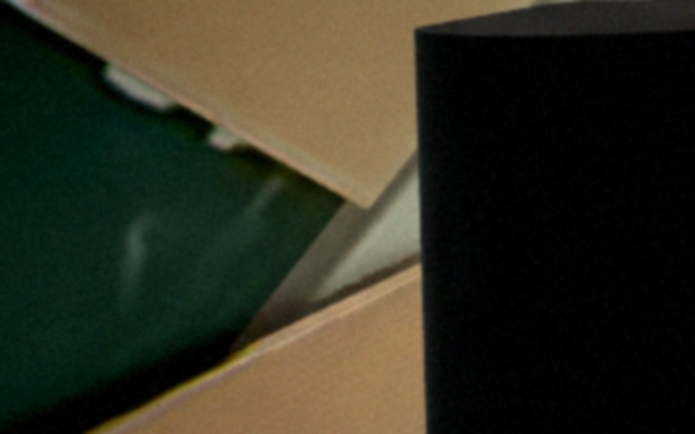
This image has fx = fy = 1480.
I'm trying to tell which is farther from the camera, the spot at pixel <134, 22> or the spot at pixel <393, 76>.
the spot at pixel <393, 76>
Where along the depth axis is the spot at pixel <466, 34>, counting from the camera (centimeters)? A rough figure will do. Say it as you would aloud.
five centimetres
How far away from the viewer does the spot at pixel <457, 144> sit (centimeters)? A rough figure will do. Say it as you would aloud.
five centimetres
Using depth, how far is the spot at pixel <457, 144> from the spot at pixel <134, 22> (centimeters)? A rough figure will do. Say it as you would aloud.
eighteen centimetres
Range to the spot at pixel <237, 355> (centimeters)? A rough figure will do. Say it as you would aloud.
twenty-seven centimetres
